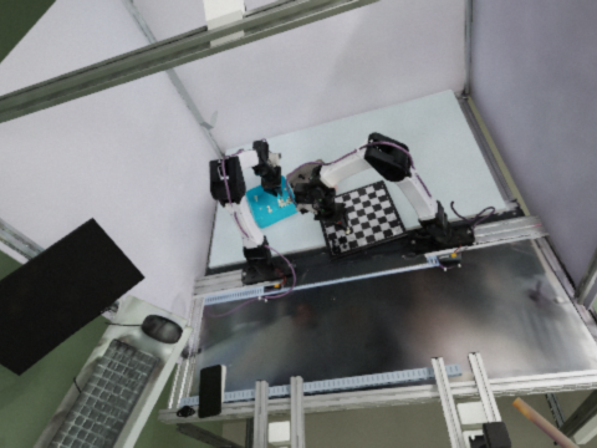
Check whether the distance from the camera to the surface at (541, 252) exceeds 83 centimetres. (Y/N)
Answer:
Y
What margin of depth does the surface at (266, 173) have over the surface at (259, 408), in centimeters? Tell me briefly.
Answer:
37.3 centimetres, approximately.
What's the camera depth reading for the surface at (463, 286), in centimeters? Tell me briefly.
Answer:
123.3 centimetres, roughly.
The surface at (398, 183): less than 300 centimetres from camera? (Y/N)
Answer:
Y
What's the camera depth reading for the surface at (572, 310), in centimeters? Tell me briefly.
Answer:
Depth: 110.3 centimetres.
